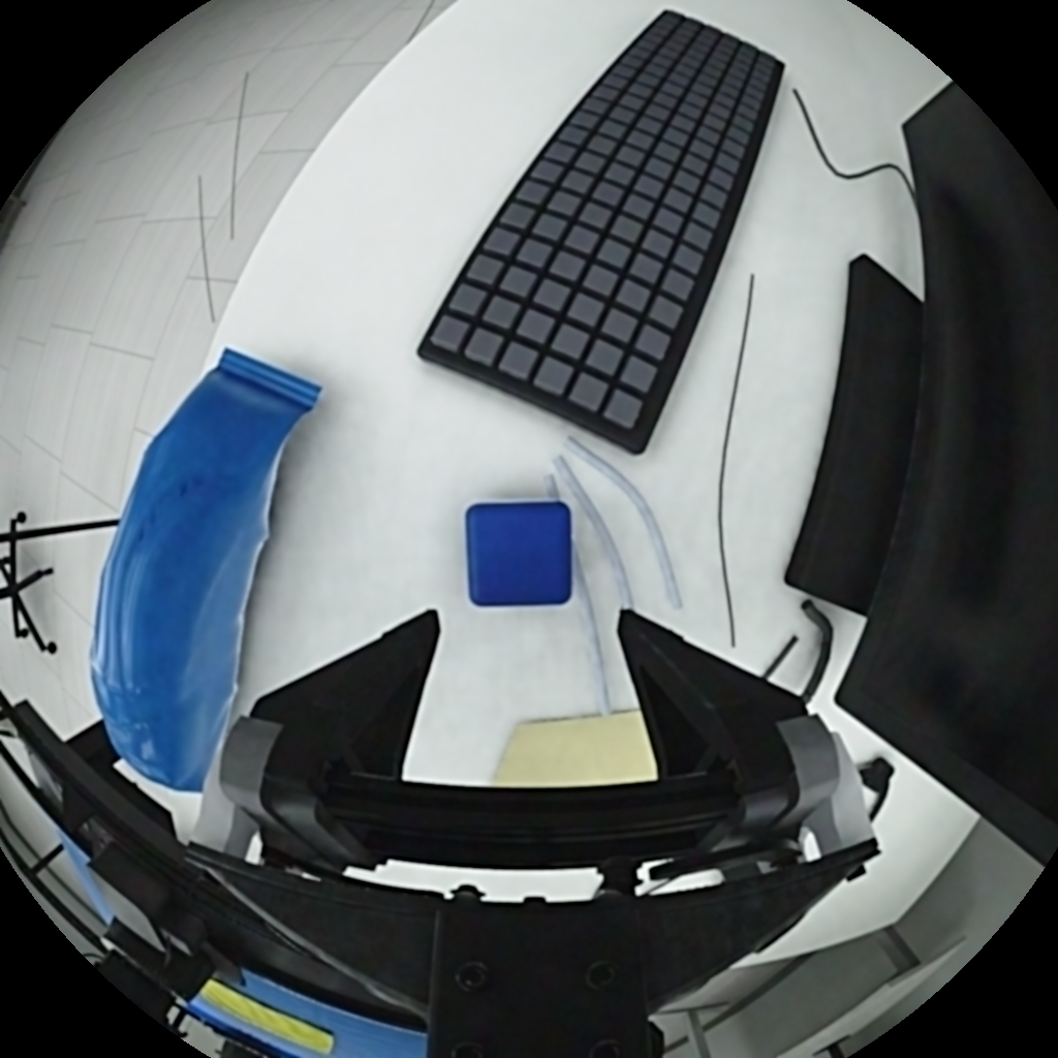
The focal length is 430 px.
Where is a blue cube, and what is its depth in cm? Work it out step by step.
Location: (517, 567)
Edges: (518, 500), (518, 607)
Apparent span = 607 - 500 = 107 px
True span ≈ 4.6 cm
Depth = focal length × true span / apparent span = 430 × 4.6 / 107 = 18.5 cm
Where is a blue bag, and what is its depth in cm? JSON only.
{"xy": [175, 537], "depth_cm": 13.6}
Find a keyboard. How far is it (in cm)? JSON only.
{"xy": [553, 266], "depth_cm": 18.2}
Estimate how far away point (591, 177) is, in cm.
17.6
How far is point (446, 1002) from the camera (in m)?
0.028
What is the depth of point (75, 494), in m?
0.910
